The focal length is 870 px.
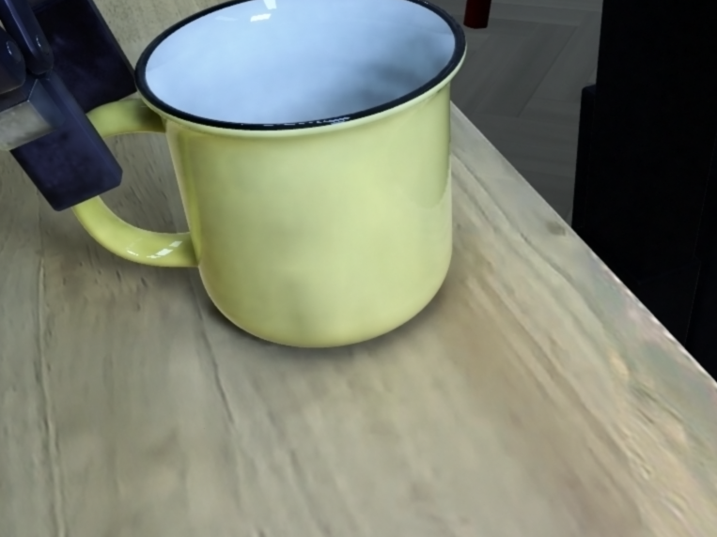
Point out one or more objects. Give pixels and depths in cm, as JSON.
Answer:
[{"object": "yellow mug", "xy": [280, 108], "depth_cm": 31.1}]

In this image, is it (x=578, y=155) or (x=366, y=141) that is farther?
(x=578, y=155)

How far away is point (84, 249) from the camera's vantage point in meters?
0.337

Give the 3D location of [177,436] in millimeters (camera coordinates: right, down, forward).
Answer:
(-54, 50, 257)

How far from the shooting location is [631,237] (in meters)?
0.619

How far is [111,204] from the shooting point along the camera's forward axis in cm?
36.1

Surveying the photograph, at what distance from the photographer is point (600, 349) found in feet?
0.891

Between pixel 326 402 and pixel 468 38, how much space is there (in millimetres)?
1932

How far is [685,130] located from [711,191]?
8.43 inches

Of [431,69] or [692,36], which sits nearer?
[431,69]

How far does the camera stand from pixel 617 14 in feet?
1.826

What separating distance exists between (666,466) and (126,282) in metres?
0.193

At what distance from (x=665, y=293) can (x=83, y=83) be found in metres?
0.480

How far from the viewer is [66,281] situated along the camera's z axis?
32.1 centimetres

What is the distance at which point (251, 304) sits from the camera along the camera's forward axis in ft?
0.879

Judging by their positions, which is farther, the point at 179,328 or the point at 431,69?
the point at 179,328

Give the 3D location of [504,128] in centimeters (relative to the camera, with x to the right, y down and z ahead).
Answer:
(28.7, -27.7, 173.6)

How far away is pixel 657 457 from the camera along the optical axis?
23.7cm
